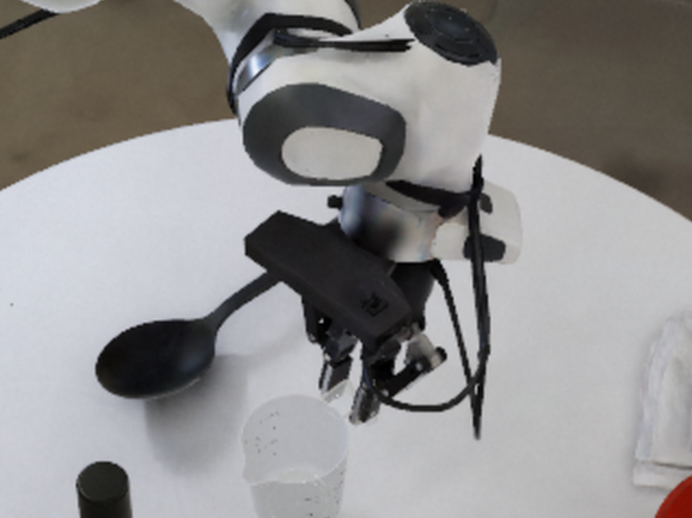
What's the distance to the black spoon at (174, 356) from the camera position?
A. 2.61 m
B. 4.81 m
A.

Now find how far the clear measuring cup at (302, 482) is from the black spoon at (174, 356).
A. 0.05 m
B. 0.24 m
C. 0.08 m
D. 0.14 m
B.

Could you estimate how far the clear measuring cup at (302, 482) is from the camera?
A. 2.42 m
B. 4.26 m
A.

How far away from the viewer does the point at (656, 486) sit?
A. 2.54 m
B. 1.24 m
A.

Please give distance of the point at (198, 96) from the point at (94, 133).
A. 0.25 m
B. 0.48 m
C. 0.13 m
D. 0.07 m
C.

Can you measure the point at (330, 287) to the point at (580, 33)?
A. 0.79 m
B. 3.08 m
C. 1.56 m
C.

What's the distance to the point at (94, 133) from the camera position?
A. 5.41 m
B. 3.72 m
B.

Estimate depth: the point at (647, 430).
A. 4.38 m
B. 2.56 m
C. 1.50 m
B.

